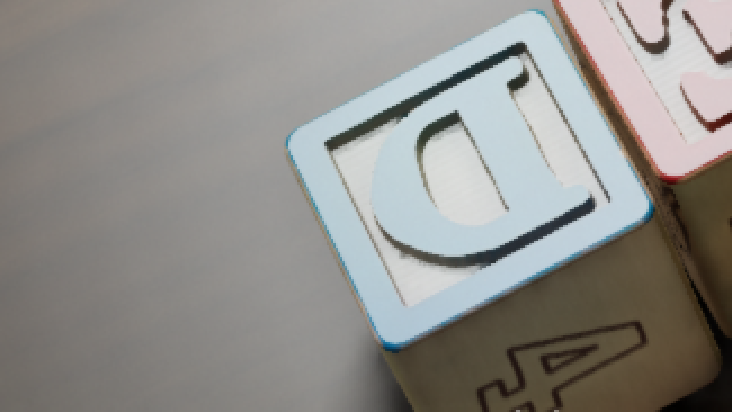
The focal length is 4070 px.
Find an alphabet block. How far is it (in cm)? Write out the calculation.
Pixel: (570, 264)
Edges: (367, 322), (643, 184)
Size in the image = √((643 − 367)² + (322 − 184)²) = 309 px
Actual size ≈ 2.9 cm
Depth = focal length × actual size ÷ size in the image = 4070 × 2.9 ÷ 309 = 38.2 cm
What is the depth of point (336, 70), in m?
0.446
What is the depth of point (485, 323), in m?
0.387
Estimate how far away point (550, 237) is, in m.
0.388
